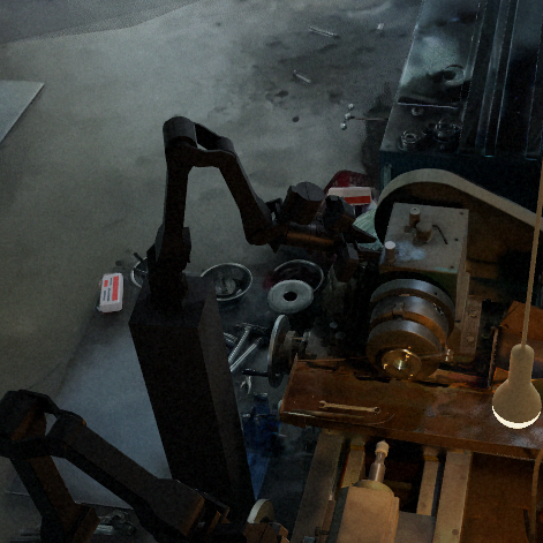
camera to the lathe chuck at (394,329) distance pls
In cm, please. Approx. 192 centimeters.
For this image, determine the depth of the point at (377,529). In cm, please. Approx. 164 centimeters.
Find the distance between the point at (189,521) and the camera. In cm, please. Approx. 132 centimeters.
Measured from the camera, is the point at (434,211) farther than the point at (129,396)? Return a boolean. False
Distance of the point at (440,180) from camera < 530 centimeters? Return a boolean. True
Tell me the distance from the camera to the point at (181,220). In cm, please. Approx. 186 centimeters.
